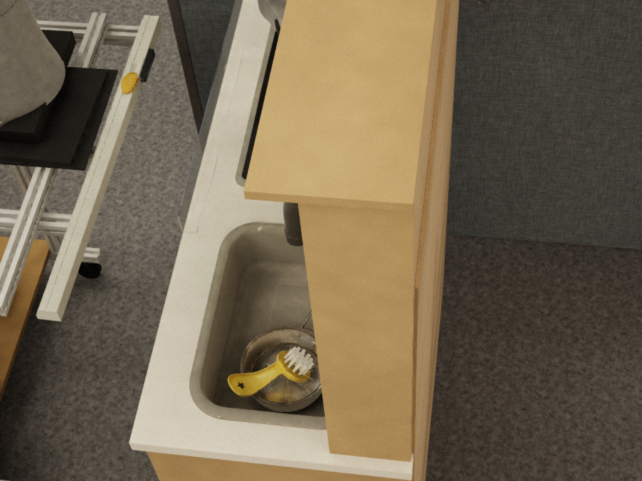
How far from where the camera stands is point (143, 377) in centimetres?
188.1

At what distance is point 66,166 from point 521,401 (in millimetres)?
878

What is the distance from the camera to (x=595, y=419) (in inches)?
70.37

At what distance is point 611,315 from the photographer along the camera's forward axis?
189.7 cm

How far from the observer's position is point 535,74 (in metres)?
1.647

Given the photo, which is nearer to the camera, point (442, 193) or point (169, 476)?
point (169, 476)

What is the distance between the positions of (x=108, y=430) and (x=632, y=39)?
1025mm

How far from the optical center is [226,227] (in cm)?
125.8

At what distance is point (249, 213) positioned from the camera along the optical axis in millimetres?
1266

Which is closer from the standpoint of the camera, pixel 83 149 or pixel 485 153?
pixel 83 149

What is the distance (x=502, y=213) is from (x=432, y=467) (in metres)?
0.466

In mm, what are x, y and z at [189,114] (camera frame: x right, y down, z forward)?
(-264, -253, 2222)

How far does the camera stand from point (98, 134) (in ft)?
7.236

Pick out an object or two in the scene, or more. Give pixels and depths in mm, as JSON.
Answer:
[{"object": "yellow brush", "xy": [301, 373], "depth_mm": 1193}]

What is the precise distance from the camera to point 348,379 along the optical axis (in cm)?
95.8

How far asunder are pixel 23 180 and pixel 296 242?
2.606 ft

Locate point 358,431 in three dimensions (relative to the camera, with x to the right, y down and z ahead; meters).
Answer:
(0.035, 0.179, 1.039)

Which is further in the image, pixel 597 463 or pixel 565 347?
pixel 565 347
